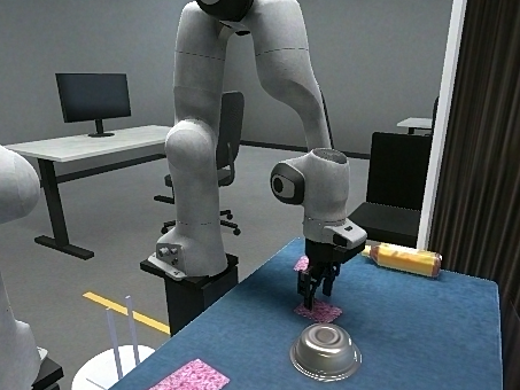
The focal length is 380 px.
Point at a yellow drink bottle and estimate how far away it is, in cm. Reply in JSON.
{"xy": [409, 255], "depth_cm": 101.1}
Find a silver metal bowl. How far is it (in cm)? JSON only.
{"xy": [324, 359], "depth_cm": 66.7}
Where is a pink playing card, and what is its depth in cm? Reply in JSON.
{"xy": [320, 311], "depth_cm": 85.0}
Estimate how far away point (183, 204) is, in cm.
90.9
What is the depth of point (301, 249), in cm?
115.7
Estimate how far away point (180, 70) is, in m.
0.81
